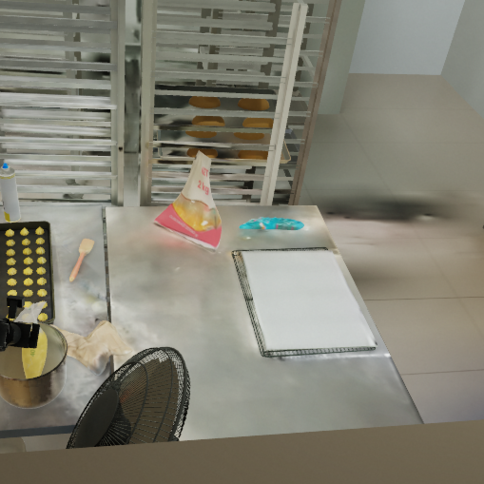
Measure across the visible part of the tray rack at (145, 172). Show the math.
True size ≈ 61.8 cm
Edges: (140, 91), (291, 94)
Size in the image = √((291 − 140)² + (94 − 91)²) = 151 px
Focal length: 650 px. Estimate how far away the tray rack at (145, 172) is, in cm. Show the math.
Depth = focal length × true size / size in the image = 650 × 61.8 / 151 = 266.0 cm
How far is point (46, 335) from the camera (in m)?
1.998
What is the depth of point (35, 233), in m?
2.643
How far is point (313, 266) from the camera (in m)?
2.606
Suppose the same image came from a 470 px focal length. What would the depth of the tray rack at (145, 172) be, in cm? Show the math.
Depth = focal length × true size / size in the image = 470 × 61.8 / 151 = 192.4 cm
